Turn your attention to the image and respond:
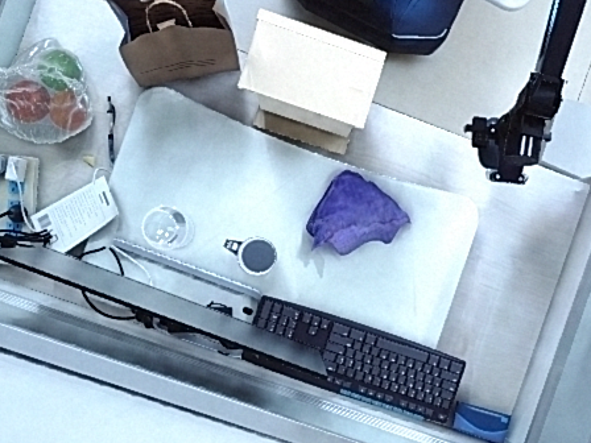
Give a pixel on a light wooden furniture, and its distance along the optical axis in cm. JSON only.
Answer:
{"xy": [326, 92], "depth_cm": 126.6}

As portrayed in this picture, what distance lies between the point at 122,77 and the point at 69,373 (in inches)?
27.16

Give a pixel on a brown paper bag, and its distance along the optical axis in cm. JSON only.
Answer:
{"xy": [187, 30], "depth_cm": 147.1}

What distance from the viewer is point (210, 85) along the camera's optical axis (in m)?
1.751

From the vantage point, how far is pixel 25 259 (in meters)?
1.329

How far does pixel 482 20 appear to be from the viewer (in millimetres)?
2521

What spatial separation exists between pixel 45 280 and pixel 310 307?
53.9 cm

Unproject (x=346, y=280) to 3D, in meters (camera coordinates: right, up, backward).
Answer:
(0.105, -0.121, -1.681)

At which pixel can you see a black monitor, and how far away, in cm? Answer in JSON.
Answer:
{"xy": [116, 292], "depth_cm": 134.0}

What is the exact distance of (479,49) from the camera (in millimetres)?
2517

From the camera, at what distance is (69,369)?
133.0 centimetres

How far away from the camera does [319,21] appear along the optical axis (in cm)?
251.4

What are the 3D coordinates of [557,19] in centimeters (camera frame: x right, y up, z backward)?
(42.2, 32.6, -131.6)

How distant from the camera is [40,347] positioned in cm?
129.1

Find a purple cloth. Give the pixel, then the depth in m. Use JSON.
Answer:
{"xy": [355, 219], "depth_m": 1.650}

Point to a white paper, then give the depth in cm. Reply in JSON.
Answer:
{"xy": [94, 215], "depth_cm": 166.9}

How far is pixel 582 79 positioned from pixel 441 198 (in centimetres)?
109.2

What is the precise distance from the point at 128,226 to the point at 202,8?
1.468 feet

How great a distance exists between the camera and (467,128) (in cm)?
151.6
